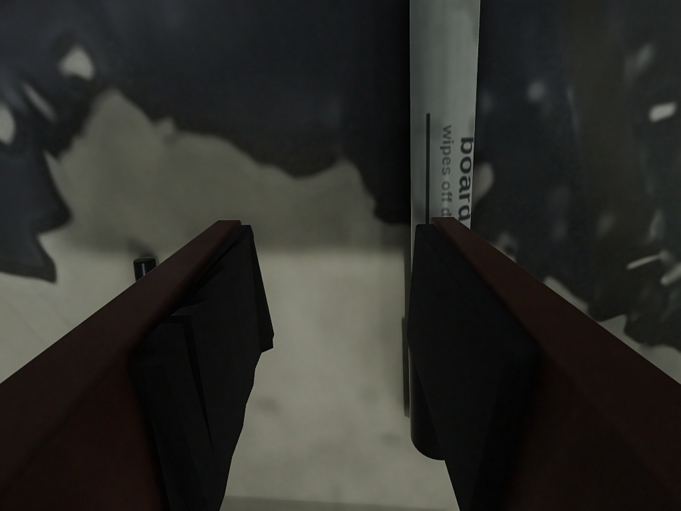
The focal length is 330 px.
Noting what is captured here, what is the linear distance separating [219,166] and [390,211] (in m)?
0.058

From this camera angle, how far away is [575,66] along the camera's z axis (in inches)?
3.86

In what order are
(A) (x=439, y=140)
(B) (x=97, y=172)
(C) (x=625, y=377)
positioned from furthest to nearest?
(B) (x=97, y=172)
(A) (x=439, y=140)
(C) (x=625, y=377)

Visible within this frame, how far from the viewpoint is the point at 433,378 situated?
0.050 m

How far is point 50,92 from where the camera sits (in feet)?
0.333

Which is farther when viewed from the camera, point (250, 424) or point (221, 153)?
point (250, 424)

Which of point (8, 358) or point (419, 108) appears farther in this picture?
point (8, 358)

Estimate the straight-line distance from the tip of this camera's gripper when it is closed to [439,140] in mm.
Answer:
50

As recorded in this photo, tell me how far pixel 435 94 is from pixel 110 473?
93 millimetres

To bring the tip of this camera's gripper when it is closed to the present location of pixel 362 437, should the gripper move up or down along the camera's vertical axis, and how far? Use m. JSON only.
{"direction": "down", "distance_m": 0.070}

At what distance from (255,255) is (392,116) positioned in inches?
2.67

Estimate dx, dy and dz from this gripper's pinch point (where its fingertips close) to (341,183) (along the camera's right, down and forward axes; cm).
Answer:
(0.1, -2.9, 4.3)

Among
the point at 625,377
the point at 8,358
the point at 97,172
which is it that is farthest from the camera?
the point at 8,358

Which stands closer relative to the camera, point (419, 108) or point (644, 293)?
point (419, 108)

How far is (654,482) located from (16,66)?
157 millimetres

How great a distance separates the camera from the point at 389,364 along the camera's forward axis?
5.03 inches

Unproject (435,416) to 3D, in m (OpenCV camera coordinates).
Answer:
(0.014, 0.024, 0.049)

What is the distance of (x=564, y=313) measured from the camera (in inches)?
1.25

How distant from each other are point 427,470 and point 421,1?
0.168 metres

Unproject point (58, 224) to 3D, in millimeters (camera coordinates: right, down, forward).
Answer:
(-97, -11, 113)

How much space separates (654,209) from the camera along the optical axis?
0.110m

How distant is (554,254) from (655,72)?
0.060m

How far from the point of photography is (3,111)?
10.3cm

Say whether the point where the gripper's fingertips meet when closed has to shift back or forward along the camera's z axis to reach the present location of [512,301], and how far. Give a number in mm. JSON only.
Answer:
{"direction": "back", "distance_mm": 31}

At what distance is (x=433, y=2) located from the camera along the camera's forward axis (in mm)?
79

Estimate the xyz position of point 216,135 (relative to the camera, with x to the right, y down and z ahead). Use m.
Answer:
(-0.039, -0.038, 0.105)

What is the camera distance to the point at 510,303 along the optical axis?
0.034 meters
